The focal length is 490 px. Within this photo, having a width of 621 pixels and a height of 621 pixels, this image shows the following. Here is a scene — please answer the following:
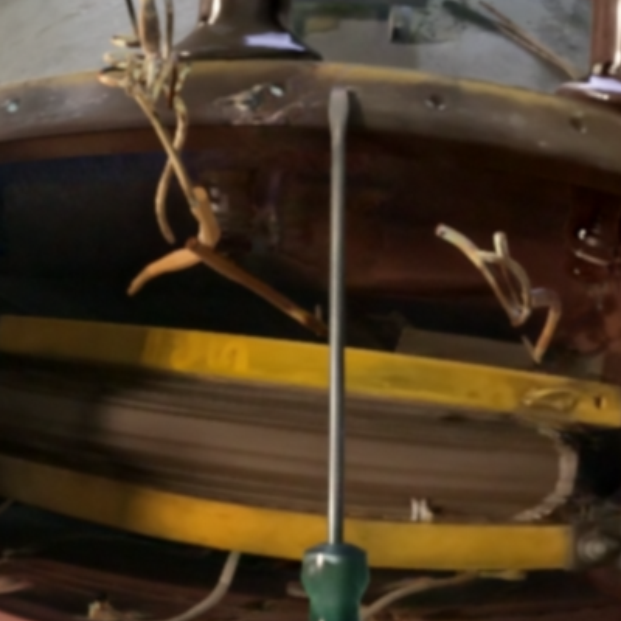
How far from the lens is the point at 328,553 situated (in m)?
0.189

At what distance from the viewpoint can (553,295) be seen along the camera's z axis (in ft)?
0.970

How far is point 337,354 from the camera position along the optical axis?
0.227 metres

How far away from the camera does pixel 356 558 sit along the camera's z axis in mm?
189

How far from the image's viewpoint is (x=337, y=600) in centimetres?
18.2

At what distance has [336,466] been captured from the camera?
210 mm

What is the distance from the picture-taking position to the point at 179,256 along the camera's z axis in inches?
16.23

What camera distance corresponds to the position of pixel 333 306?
0.774ft
